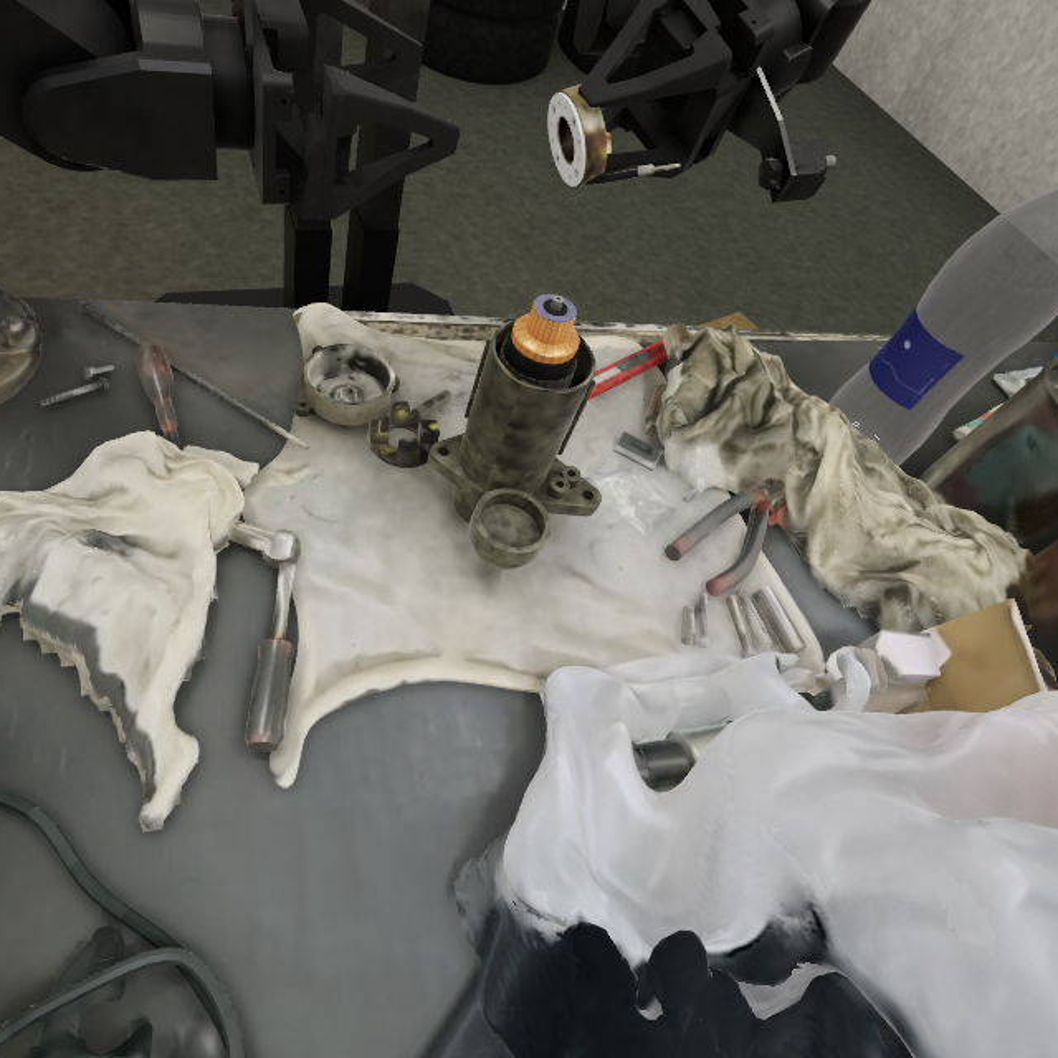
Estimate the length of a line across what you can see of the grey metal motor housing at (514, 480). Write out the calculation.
Real span ≈ 14.8 cm
Endpoints: (507, 322), (519, 566)
Apparent span = √((519 - 507)² + (566 - 322)²) = 244 px
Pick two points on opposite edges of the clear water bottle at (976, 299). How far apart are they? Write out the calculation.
Real span ≈ 7.7 cm
Endpoints: (943, 266), (1022, 345)
Apparent span = √((1022 - 943)² + (345 - 266)²) = 112 px
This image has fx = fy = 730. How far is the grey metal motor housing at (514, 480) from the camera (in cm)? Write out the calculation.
Depth = focal length × real span / apparent span = 730 × 14.8 / 244 = 44.3 cm
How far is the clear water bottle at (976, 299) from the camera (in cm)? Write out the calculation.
Depth = focal length × real span / apparent span = 730 × 7.7 / 112 = 50.2 cm
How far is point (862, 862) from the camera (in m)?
0.313
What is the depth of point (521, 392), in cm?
41.1
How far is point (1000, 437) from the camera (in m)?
0.561
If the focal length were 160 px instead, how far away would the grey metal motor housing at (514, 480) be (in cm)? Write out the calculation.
Depth = focal length × real span / apparent span = 160 × 14.8 / 244 = 9.7 cm
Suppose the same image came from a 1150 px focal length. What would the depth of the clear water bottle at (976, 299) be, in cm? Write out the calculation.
Depth = focal length × real span / apparent span = 1150 × 7.7 / 112 = 79.1 cm
